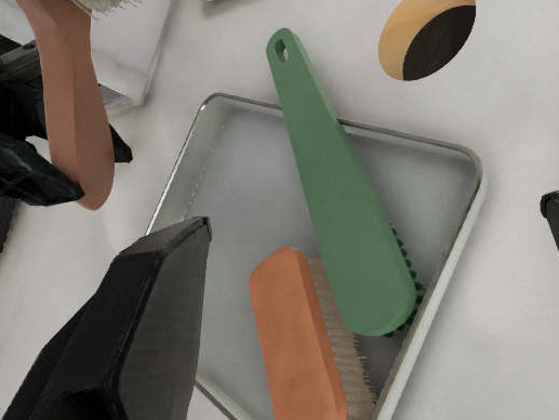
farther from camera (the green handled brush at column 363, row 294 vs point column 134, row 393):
the green handled brush at column 363, row 294
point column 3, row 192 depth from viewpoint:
24.0 centimetres
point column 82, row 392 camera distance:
6.4 centimetres
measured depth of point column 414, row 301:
22.4 centimetres
